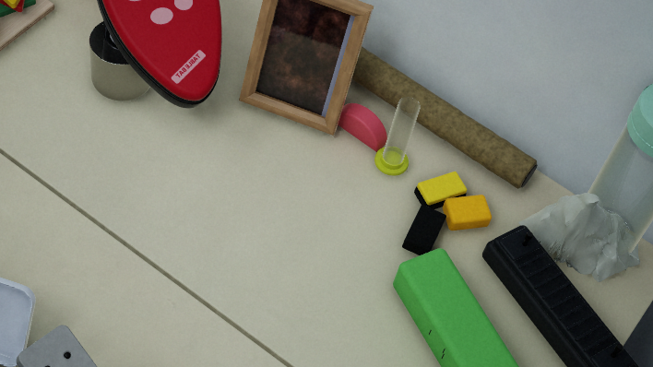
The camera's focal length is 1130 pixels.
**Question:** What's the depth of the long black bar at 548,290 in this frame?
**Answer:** I'd say 118.2 centimeters.

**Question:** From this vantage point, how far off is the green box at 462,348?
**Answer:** It's 112.3 centimeters away.

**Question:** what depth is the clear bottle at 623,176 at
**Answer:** The camera is 115.6 centimeters from the clear bottle at 623,176.

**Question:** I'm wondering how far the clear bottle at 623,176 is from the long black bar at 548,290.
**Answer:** The distance is about 14.1 centimeters.

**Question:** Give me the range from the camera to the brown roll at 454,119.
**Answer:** Somewhere near 129.9 centimeters.

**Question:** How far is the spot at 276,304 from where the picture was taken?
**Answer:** Depth: 117.4 centimeters.

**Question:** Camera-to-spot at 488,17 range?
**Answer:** The camera is 122.5 centimeters from the spot at 488,17.

